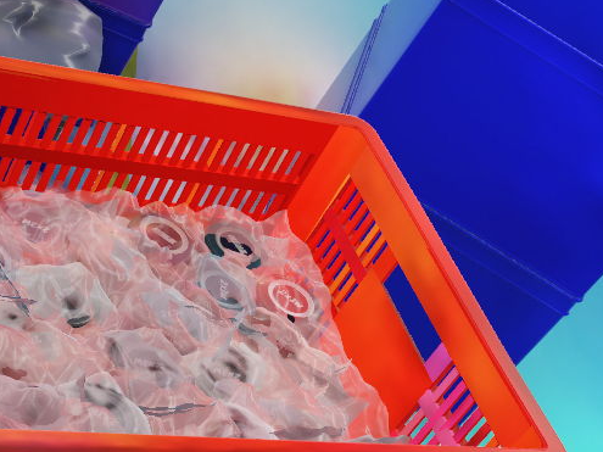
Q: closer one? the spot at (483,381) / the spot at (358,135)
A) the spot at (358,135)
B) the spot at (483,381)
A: B
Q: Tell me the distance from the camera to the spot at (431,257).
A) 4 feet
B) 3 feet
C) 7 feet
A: A
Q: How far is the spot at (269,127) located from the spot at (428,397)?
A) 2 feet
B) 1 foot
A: B
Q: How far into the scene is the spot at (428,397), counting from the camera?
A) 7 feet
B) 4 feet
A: B
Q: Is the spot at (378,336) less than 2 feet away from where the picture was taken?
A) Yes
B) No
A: B
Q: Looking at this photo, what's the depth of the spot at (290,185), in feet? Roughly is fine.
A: 5 feet.
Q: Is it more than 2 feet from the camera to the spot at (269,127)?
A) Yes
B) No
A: A
